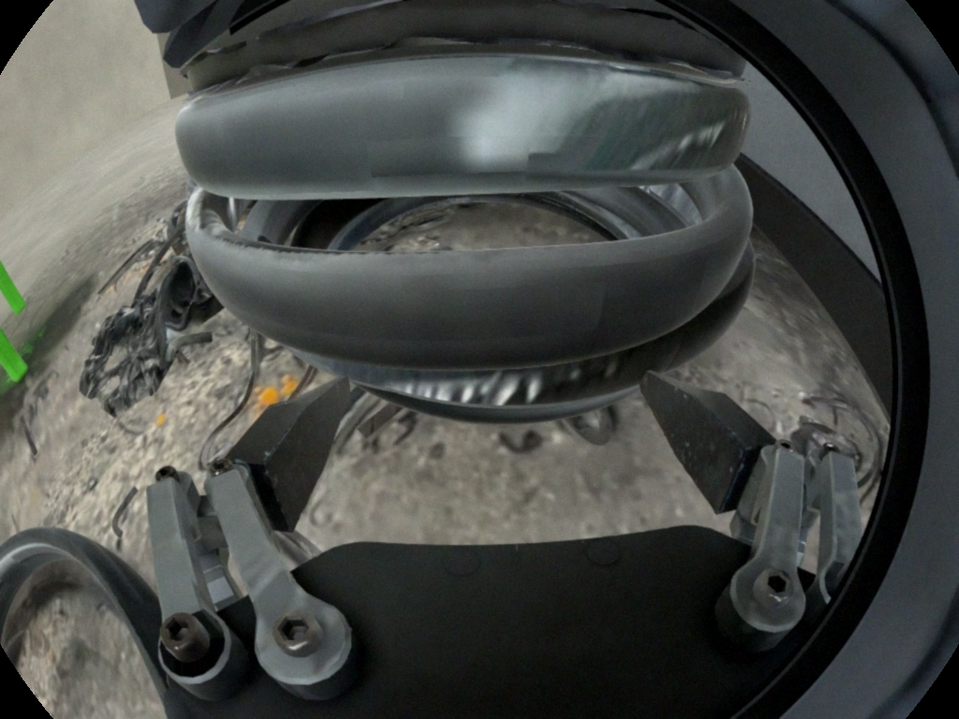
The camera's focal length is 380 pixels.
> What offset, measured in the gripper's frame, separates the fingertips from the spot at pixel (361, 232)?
10.0 centimetres left, 4.0 centimetres up and 19.4 centimetres forward
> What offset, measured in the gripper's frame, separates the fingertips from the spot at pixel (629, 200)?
11.4 centimetres right, 6.9 centimetres up and 16.1 centimetres forward
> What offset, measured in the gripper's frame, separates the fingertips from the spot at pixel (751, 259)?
11.9 centimetres right, 4.4 centimetres up and 1.8 centimetres forward
